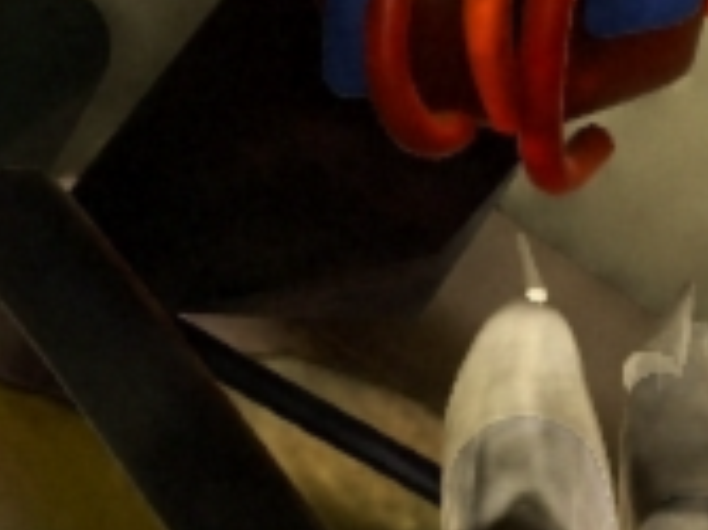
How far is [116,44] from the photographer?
1.618 feet

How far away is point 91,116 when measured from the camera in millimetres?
501

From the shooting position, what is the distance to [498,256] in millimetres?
461

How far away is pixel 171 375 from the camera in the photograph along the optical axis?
30.4 centimetres

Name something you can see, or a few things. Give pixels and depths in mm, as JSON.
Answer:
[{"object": "small black tripod", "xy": [158, 404], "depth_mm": 301}]

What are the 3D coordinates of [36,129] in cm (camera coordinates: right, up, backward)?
(-6.1, 2.6, -45.2)

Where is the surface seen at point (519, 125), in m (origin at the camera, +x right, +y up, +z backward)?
(0.023, 0.019, -0.318)

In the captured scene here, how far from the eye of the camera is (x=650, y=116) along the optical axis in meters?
0.466

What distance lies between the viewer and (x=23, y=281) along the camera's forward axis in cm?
31.7

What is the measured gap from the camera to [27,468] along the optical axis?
15.06 inches

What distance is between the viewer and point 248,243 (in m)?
0.365
